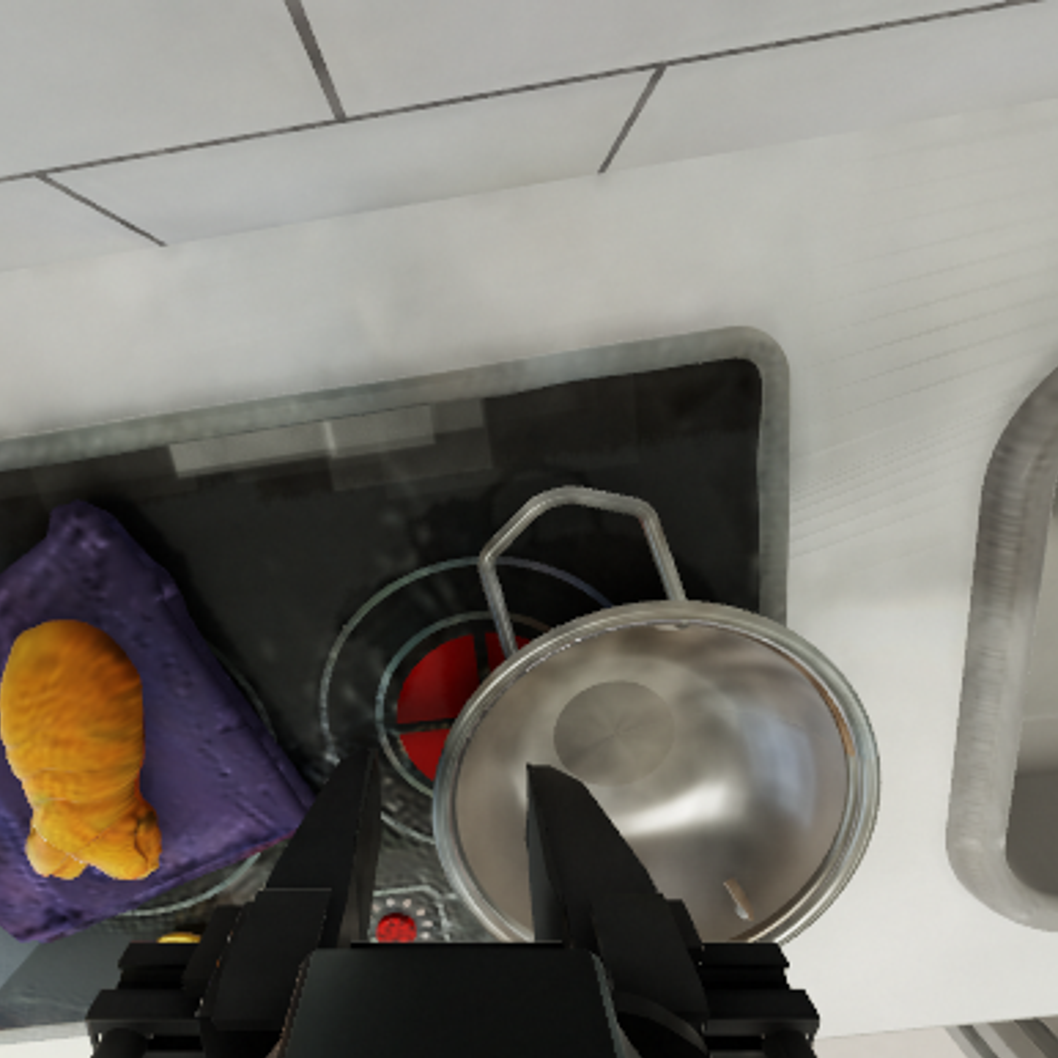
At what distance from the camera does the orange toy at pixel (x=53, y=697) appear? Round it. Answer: 12cm
